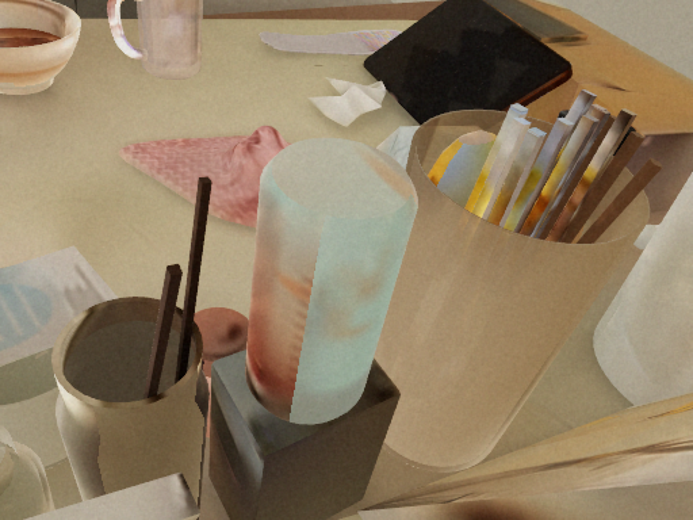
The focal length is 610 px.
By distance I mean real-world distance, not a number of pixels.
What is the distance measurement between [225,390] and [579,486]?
168mm

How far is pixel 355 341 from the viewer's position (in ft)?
0.844

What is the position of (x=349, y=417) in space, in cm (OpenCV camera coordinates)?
(0.2, 7.8, 30.4)

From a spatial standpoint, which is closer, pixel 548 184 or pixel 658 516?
pixel 658 516

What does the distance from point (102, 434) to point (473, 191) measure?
212mm

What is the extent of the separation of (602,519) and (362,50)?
833mm

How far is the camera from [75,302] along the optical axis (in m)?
0.379

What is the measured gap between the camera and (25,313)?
0.367 m

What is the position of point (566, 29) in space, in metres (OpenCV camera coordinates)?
(0.294, -0.308, 0.817)

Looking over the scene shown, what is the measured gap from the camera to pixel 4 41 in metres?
0.700

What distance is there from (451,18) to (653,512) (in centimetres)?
78.0

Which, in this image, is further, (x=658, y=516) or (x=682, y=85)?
(x=682, y=85)

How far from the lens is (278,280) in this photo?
0.780 feet

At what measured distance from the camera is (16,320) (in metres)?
0.362

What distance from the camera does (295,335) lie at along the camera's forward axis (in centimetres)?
25.0

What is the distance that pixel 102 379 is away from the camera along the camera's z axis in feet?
0.898

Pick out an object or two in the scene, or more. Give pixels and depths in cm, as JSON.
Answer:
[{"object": "white insole", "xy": [328, 44], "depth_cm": 93.1}]

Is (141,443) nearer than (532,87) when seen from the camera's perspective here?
Yes
